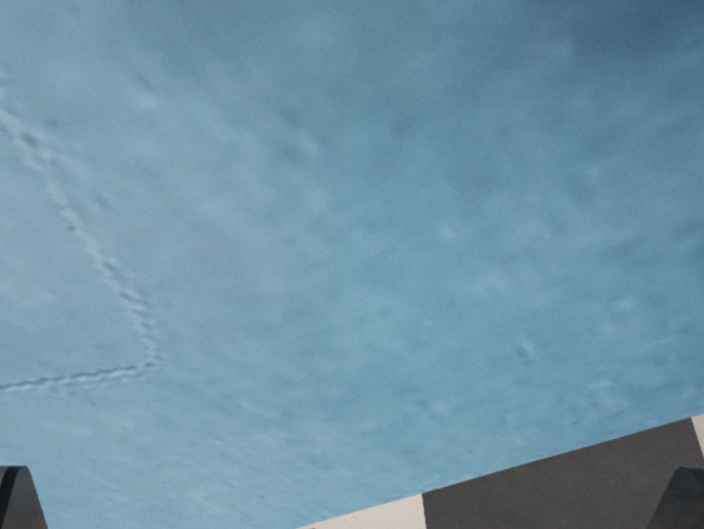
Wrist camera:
- camera range to the spot at (432, 75): 16.1 cm
- relative depth the spot at (13, 402) wrt the spot at (305, 125): 7.9 cm
- the spot at (642, 17) z distance from camera: 15.5 cm
